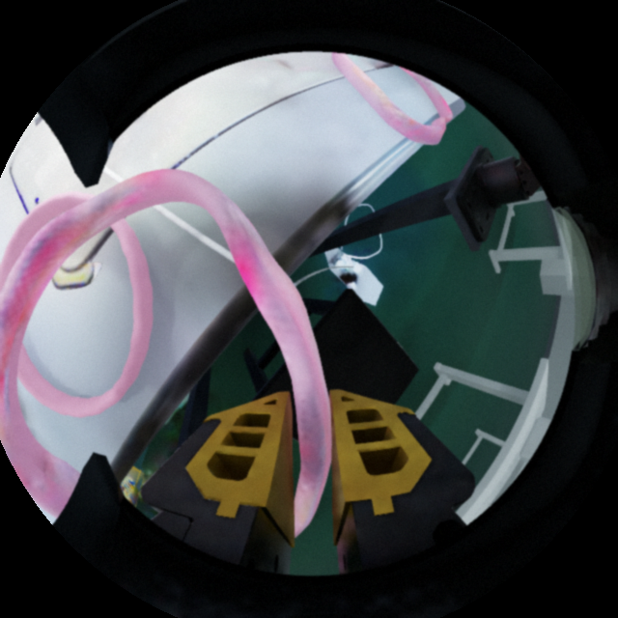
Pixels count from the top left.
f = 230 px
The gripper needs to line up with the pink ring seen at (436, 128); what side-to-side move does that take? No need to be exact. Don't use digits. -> right: six inches
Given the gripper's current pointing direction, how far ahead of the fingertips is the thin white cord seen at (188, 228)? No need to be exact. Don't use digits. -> three inches
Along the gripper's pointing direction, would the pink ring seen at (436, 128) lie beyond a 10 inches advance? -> no
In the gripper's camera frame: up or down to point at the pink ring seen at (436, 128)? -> up
